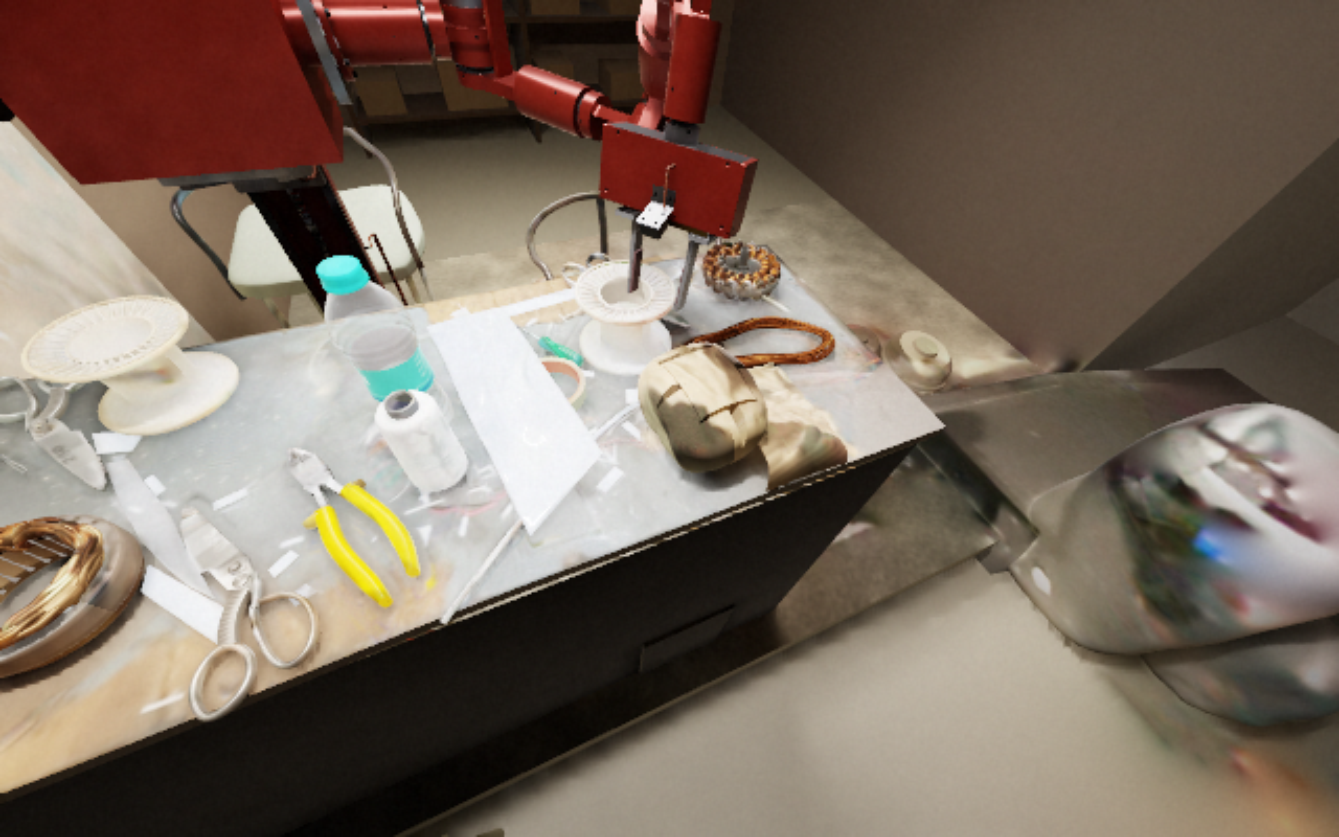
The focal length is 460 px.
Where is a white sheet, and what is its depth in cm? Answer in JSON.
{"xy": [486, 346], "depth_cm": 64.1}
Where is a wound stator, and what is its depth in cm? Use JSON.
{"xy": [42, 628], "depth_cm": 37.4}
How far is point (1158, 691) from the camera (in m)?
1.420
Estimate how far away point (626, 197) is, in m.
0.518
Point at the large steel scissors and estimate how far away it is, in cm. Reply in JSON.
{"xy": [57, 446], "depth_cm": 50.8}
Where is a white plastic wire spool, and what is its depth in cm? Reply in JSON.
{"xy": [124, 358], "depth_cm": 49.5}
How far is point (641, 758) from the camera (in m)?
1.223
